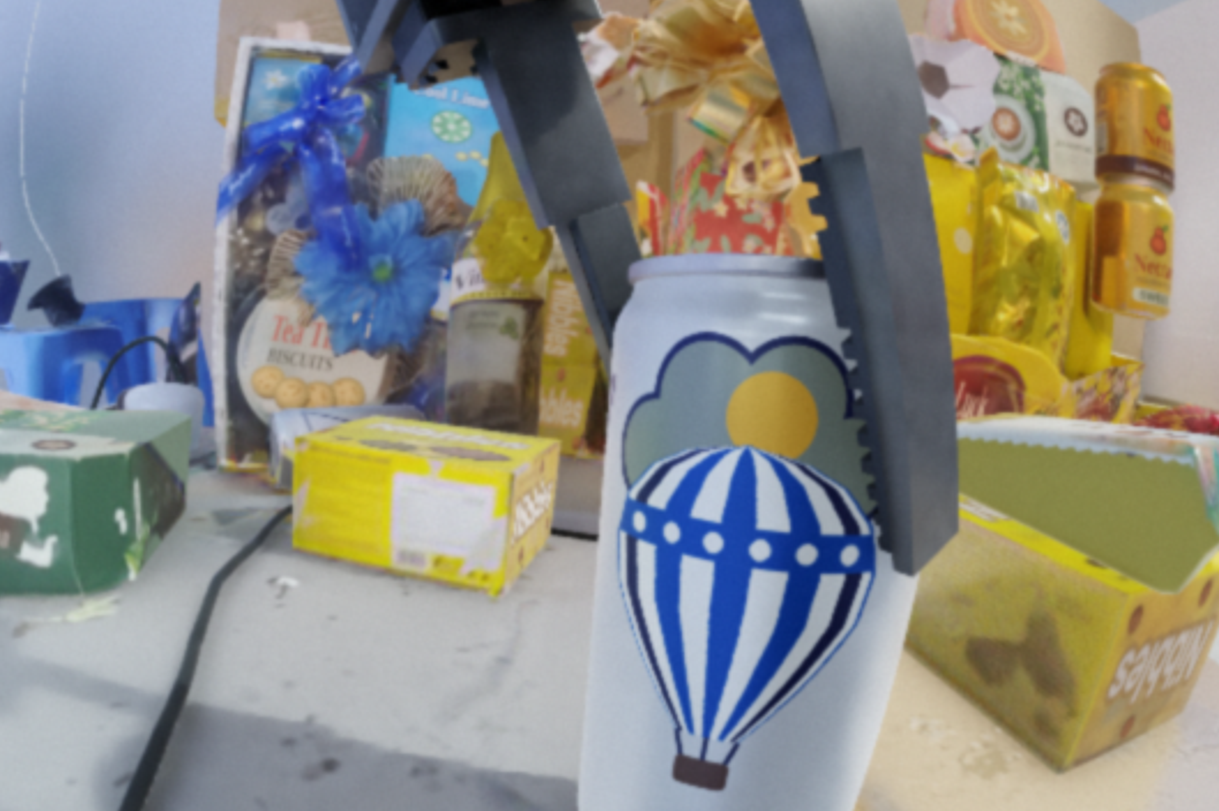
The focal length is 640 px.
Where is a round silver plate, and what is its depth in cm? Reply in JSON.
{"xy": [934, 786], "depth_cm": 13.7}
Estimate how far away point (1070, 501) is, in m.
0.150
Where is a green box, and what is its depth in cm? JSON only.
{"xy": [5, 480], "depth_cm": 18.7}
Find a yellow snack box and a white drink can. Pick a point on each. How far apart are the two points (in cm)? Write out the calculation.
Yellow snack box: at (409, 514), depth ≈ 27.7 cm
White drink can: at (701, 549), depth ≈ 8.5 cm
Difference across the image ≈ 9.5 cm
Depth difference = 27.7 - 8.5 = 19.2 cm
Total distance = sqrt(difference across the image^2 + depth difference^2) = sqrt(9.5^2 + 19.2^2) = 21.4 cm
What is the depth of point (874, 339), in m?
0.067
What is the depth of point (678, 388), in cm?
8.5
